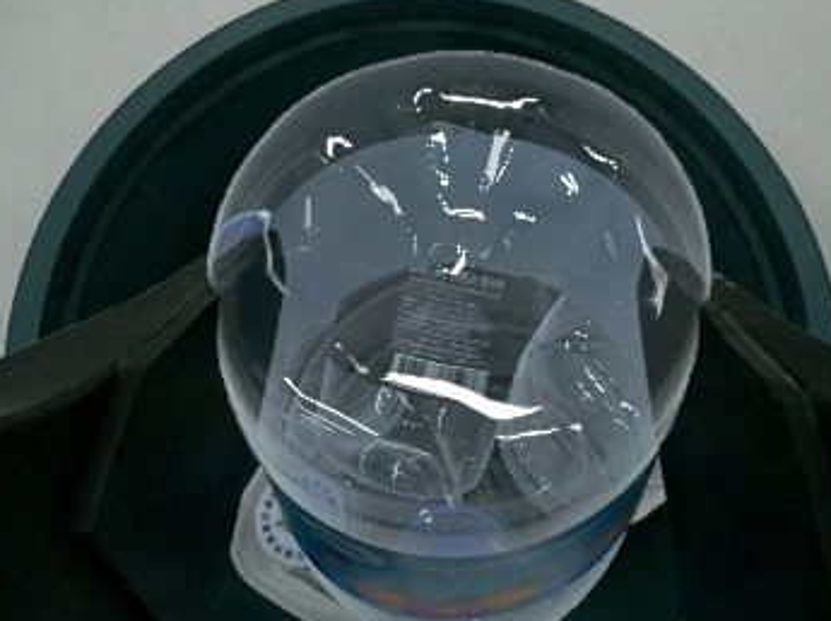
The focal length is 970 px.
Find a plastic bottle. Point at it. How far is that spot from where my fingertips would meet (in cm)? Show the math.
Where the fingertips would meet: pixel (460, 226), depth ≈ 14.5 cm
Plastic bottle: pixel (463, 208), depth ≈ 13.0 cm
Ahead = object depth − fingertip depth = 13.0 − 14.5 = -1.5 cm
Right of the fingertips ≈ 0.0 cm
Down from the fingertips ≈ -0.3 cm
Total distance = √(ahead² + right² + down²) = √((-1.5)² + 0.0² + (-0.3)²) = 1.5 cm
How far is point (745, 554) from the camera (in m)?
0.099
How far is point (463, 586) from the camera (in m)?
0.133
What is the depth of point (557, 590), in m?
0.150
